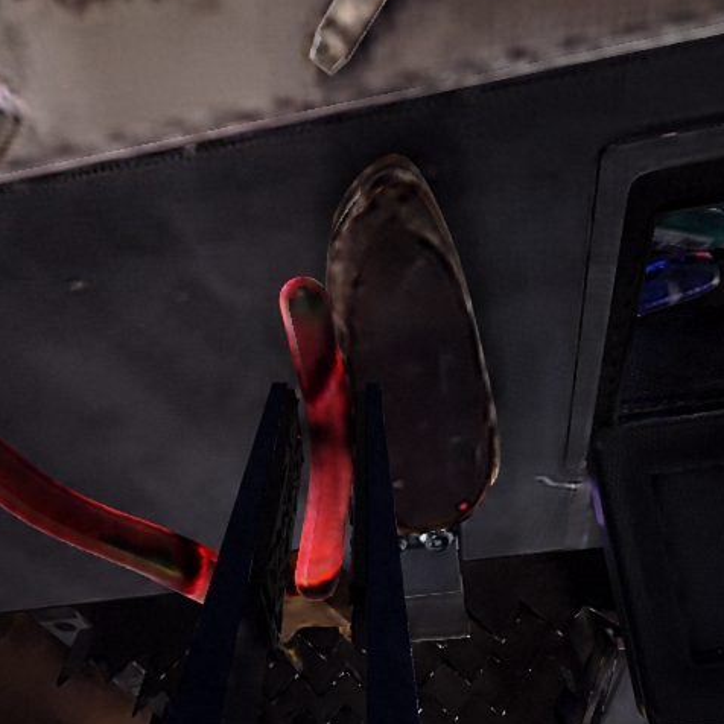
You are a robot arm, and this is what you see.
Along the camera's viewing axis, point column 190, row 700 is 2.5 in out.
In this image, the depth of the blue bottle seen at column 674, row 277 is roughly 9.8 in.
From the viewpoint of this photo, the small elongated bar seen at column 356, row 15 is 4.0 in away.
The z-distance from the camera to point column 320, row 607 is 6.7 in.
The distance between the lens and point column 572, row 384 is 8.0 in.
